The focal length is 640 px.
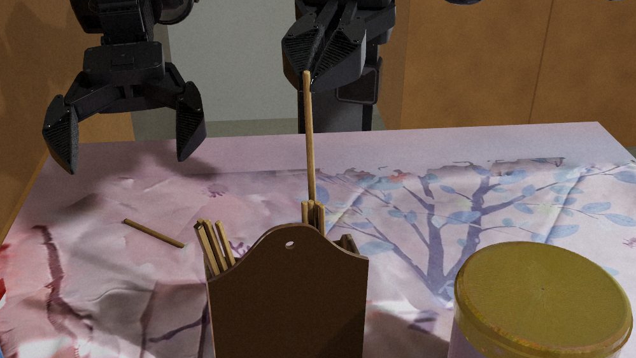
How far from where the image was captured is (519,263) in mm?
522

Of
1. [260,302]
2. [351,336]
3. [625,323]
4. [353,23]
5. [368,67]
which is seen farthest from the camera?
[368,67]

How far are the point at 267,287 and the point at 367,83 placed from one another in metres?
0.247

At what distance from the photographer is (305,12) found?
21.53 inches

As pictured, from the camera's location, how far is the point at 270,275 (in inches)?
21.19

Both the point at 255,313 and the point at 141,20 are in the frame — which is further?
the point at 141,20

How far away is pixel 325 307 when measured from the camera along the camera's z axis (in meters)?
0.574

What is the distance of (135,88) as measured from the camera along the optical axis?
0.668m

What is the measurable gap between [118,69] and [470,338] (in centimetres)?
42.2

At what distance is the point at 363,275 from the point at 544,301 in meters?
0.153

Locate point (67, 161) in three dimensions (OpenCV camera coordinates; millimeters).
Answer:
(-228, -16, 583)

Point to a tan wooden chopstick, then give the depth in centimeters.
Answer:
(309, 124), 48.5 centimeters

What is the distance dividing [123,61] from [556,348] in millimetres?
477

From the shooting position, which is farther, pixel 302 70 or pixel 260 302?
pixel 260 302

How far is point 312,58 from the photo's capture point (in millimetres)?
490

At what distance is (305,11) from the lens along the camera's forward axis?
549mm

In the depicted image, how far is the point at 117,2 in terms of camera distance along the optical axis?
2.194ft

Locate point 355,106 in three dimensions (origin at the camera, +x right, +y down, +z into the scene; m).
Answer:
(0.073, -0.140, 1.246)
